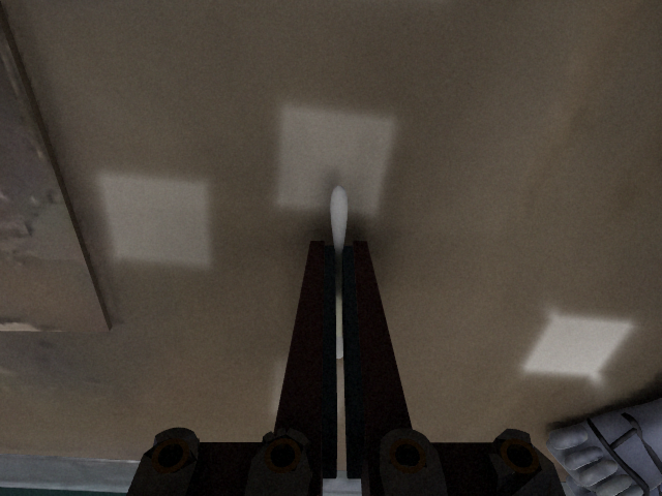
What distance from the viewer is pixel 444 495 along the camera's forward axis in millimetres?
68

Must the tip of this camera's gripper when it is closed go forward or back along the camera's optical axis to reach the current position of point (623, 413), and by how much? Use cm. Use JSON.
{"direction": "forward", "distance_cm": 5.7}

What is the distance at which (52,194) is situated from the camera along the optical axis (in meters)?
0.129

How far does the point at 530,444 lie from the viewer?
75 mm

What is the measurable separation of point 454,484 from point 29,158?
13.0 cm

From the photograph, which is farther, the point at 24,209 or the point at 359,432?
the point at 24,209

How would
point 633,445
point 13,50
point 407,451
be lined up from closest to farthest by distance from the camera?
point 407,451
point 13,50
point 633,445

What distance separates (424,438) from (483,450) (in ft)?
0.039

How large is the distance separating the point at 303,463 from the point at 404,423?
0.071 feet

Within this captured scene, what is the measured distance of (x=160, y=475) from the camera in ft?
0.230

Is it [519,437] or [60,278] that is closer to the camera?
[519,437]

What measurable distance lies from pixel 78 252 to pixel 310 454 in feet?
0.346

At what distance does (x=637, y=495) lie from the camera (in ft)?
0.602

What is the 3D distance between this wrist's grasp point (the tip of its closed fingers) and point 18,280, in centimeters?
10.8

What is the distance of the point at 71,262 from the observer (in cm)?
14.4

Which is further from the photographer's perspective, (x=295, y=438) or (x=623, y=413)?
(x=623, y=413)

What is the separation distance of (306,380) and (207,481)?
2.6 centimetres

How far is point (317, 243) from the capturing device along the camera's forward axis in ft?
0.425

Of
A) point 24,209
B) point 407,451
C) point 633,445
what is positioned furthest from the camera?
point 633,445

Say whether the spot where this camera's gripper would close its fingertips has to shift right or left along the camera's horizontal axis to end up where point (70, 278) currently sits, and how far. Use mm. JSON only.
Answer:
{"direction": "left", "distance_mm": 89}

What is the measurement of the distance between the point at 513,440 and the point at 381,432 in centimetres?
2.3

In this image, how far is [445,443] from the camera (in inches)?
3.13

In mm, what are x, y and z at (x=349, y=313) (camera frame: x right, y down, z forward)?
(4, 16, 108)

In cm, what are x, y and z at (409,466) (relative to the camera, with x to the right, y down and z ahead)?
(1.3, 3.5, 7.1)

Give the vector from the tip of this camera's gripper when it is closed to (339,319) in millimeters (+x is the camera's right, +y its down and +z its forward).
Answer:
(1, 16, 12)

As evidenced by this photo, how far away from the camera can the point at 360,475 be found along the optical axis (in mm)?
93

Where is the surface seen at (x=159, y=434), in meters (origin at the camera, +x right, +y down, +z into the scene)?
(-0.029, 0.032, 0.076)
